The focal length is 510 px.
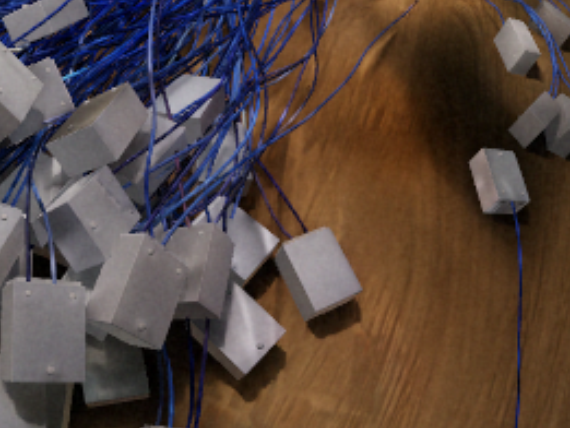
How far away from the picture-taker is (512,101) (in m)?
0.335

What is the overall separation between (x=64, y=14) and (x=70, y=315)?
139mm

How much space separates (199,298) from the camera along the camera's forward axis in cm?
17.4

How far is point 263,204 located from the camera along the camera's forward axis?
0.803ft

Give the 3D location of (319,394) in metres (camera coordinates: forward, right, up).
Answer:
(0.211, 0.018, -0.076)

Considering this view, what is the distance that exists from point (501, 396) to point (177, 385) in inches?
6.34

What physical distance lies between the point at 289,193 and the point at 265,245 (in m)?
0.043

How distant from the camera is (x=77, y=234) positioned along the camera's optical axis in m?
0.160

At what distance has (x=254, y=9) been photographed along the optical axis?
0.857 ft

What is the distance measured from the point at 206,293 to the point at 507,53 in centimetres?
29.7

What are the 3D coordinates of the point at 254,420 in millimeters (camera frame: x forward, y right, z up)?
(199, -10, -84)

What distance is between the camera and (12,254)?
0.151m

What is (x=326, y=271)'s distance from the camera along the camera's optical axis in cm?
21.9

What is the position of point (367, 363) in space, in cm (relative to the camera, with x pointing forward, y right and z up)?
(22.3, 4.0, -6.6)

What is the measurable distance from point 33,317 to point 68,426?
6.6 centimetres

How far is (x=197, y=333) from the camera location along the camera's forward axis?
7.78 inches

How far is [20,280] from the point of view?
140 mm
